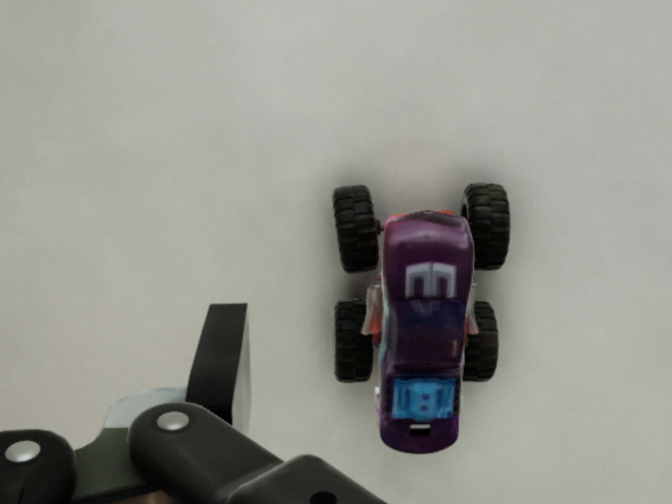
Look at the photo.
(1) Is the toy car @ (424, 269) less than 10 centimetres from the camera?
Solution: no
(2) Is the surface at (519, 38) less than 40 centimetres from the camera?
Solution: yes
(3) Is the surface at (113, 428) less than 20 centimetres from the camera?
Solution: yes
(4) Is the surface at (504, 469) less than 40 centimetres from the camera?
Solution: yes
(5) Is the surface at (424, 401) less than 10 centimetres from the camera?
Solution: no
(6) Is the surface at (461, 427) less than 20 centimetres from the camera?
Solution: no
